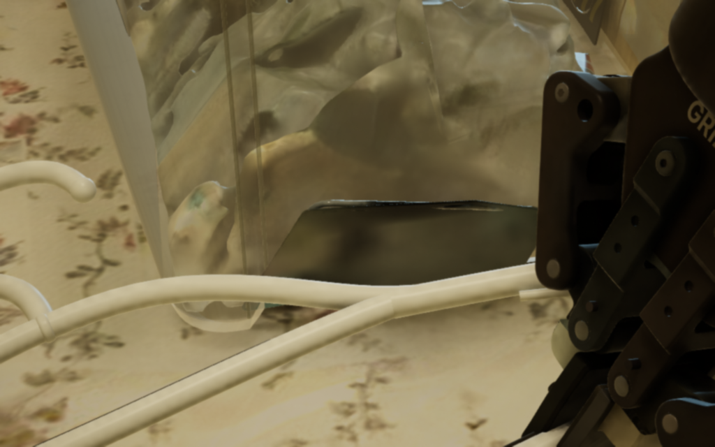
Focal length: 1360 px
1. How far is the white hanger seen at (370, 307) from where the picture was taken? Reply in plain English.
Its depth is about 42.5 cm.
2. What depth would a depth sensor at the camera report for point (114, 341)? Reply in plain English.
Point (114, 341) sits about 70.7 cm away.
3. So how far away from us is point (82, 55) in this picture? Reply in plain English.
Maybe 95.1 cm.
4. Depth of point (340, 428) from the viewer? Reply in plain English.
65.4 cm.
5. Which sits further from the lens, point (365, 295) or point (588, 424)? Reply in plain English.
Point (365, 295), it's more distant.
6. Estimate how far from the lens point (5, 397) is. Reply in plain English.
Roughly 67.6 cm from the viewpoint.
